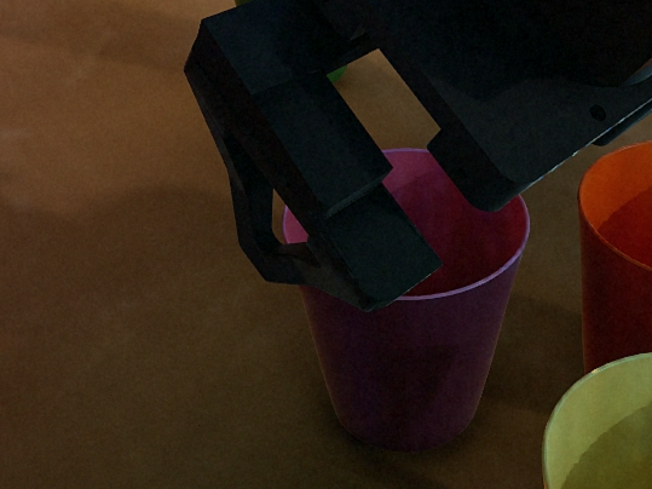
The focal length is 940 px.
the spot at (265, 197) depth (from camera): 23.9 centimetres.
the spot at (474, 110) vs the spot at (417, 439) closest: The spot at (474, 110).
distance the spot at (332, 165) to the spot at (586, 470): 11.9 centimetres.
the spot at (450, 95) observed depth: 17.8 centimetres.
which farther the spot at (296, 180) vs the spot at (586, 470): The spot at (586, 470).
